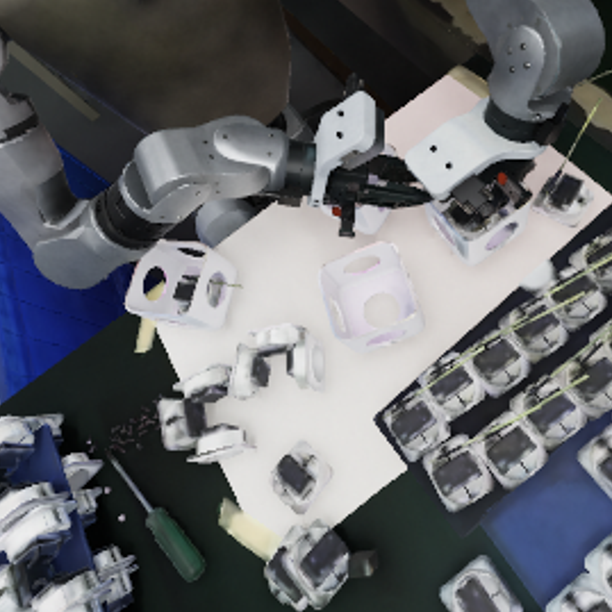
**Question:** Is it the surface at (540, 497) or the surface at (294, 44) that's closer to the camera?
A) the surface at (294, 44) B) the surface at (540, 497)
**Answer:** B) the surface at (540, 497)

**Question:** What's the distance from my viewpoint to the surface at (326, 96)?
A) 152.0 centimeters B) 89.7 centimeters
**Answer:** A) 152.0 centimeters

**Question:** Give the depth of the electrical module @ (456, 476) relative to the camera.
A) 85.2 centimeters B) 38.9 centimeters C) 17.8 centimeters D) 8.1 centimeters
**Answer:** B) 38.9 centimeters

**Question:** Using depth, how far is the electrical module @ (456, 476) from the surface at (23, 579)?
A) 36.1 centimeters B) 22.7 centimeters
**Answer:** A) 36.1 centimeters

